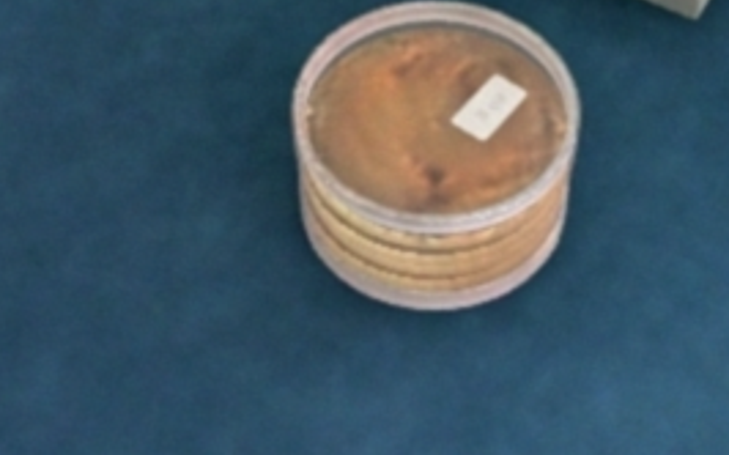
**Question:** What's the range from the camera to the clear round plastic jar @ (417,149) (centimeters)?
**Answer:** 58.0

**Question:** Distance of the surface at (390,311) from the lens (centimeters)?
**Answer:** 60.5

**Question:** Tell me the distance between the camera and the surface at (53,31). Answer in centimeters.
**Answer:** 67.3

